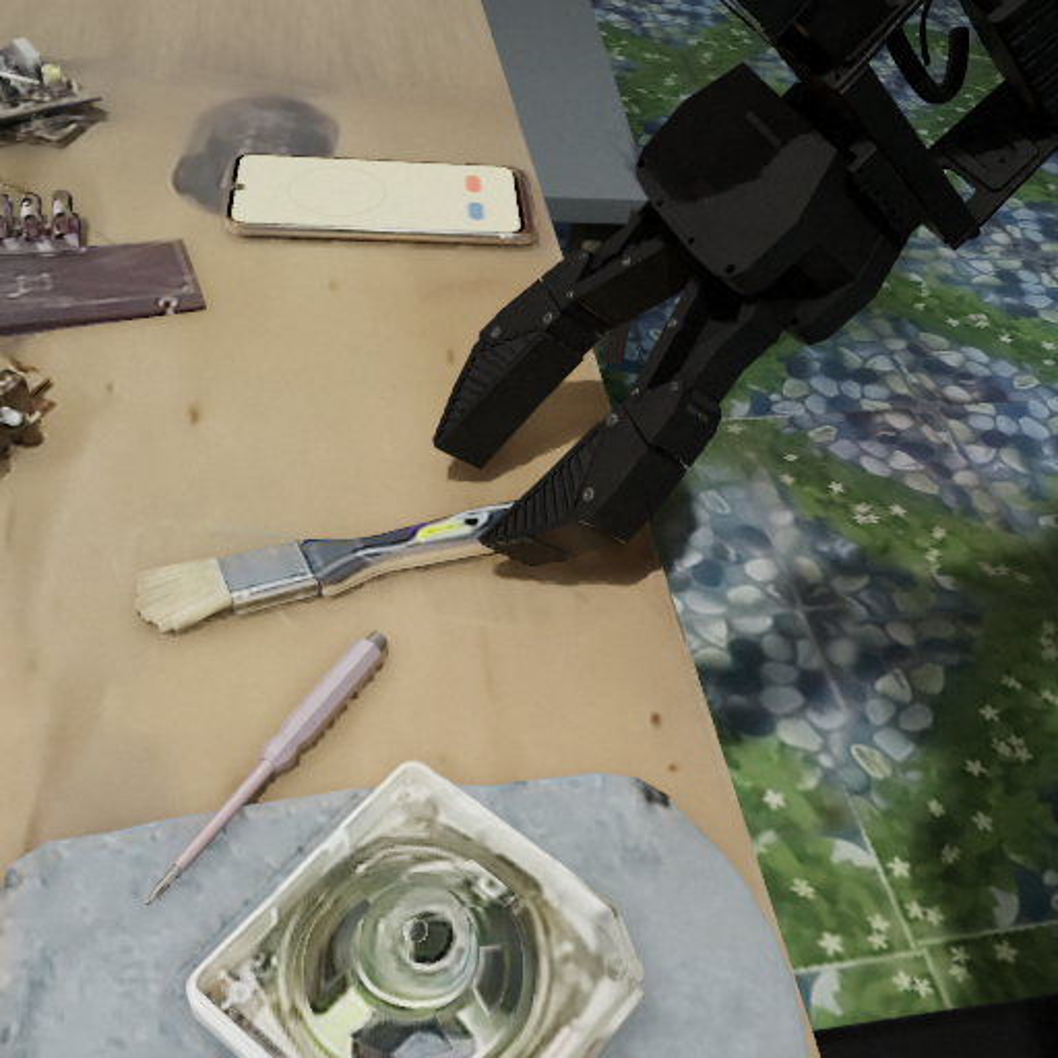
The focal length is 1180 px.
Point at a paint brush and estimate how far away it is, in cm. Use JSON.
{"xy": [261, 569], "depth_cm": 44.9}
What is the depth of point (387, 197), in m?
0.646
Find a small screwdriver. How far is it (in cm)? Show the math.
Pixel: (356, 672)
Opposite edges: (149, 905), (382, 633)
Apparent size = sqrt((382 - 149)**2 + (905 - 633)**2) = 358 px
Physical size ~ 12.1 cm
Distance from the camera = focal length * physical size / apparent size = 1180 * 12.1 / 358 = 39.9 cm
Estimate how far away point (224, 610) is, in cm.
43.8
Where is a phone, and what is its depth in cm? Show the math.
Pixel: (399, 211)
Opposite edges: (229, 194), (535, 209)
Apparent size = sqrt((535 - 229)**2 + (209 - 194)**2) = 306 px
Physical size ~ 16.5 cm
Distance from the camera = focal length * physical size / apparent size = 1180 * 16.5 / 306 = 63.6 cm
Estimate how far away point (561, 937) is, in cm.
35.6
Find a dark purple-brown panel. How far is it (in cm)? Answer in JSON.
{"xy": [63, 277], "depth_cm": 57.6}
